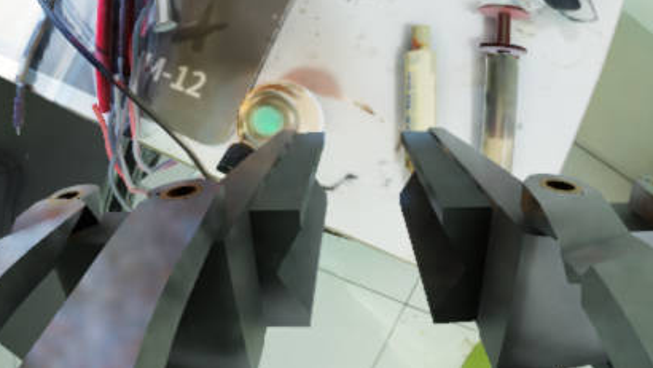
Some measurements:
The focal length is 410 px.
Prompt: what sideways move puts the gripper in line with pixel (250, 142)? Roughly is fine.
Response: left: 5 cm

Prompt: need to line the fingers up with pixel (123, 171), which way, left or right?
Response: left

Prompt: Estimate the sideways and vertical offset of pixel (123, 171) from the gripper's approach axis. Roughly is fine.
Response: left: 16 cm, down: 4 cm

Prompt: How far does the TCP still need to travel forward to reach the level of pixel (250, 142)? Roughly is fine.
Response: approximately 7 cm

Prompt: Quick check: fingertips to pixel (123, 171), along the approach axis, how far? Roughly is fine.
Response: approximately 14 cm

